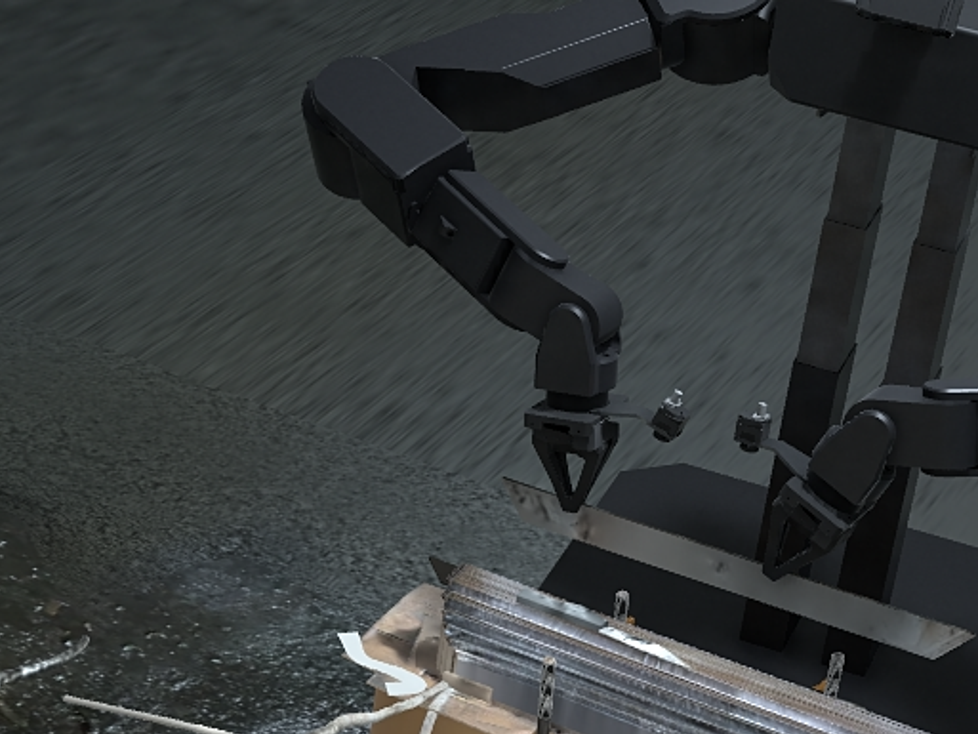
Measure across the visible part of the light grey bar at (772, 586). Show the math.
Physical span ≈ 43.0 cm
Opposite edges: (511, 499), (954, 647)
Apparent span = √((954 − 511)² + (647 − 499)²) = 467 px
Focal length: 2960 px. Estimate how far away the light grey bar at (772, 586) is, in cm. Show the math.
Distance = focal length × physical span ÷ apparent span = 2960 × 43.0 ÷ 467 = 272.5 cm
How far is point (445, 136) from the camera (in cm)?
270.0
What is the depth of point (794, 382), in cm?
309.8
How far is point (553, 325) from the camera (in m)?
2.625
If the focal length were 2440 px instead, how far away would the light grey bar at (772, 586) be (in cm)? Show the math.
Distance = focal length × physical span ÷ apparent span = 2440 × 43.0 ÷ 467 = 224.7 cm
